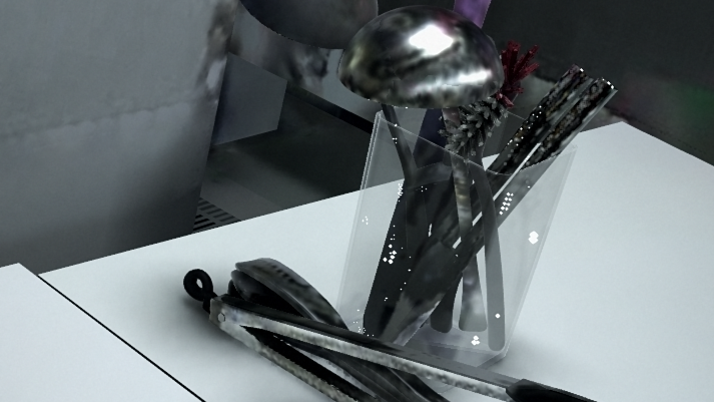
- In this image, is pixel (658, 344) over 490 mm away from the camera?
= Yep
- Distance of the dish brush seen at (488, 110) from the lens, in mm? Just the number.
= 861
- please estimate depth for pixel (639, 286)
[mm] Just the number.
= 1175
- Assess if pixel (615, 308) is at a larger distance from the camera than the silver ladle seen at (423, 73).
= Yep
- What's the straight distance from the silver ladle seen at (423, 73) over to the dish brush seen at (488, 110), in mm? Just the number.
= 120
